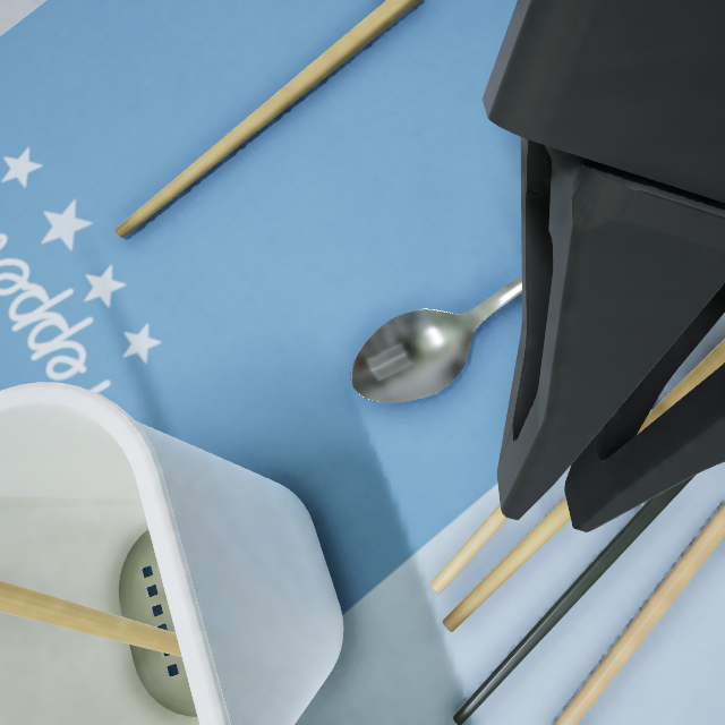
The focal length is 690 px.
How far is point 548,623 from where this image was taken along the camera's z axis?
19.5cm

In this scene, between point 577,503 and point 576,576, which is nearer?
point 577,503

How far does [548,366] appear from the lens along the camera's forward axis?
10.5 centimetres

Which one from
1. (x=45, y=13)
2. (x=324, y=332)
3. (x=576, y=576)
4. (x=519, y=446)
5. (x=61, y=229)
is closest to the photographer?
(x=519, y=446)

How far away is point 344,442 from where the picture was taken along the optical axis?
21.9cm

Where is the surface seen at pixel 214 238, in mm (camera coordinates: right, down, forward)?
(-51, -43, 241)

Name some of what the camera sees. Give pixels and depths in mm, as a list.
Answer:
- plain wooden chopstick (529, 551): 199 mm
- silver spoon (416, 363): 220 mm
- black chopstick (534, 639): 195 mm

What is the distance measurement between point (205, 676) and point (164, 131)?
211 millimetres

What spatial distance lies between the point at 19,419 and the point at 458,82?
192mm

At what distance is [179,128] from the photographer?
0.25 m

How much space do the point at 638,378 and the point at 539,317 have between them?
38mm

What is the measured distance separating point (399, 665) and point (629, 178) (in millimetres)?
165

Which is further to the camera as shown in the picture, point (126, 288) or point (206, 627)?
point (126, 288)

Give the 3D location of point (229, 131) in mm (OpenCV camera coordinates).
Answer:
(-48, -83, 250)

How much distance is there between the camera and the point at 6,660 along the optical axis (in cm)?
15.9

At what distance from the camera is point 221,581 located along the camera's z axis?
0.372ft

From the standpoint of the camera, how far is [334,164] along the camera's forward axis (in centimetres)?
24.2

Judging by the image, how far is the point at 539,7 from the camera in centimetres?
7.3
